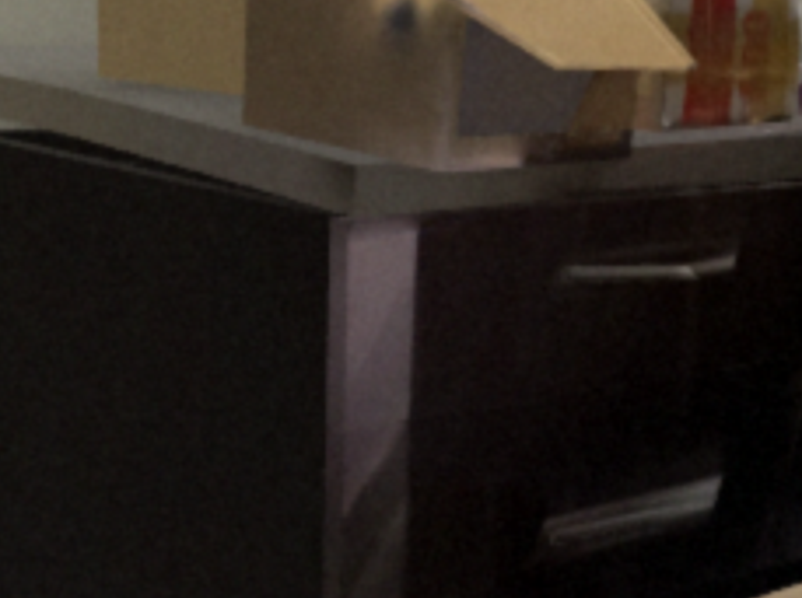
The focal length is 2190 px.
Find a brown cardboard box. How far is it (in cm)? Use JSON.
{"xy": [415, 71], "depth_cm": 132.5}
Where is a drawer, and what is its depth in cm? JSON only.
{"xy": [688, 281], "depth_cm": 157.9}
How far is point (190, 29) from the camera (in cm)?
153.9
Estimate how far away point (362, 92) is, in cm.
135.7
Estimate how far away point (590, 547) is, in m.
1.568
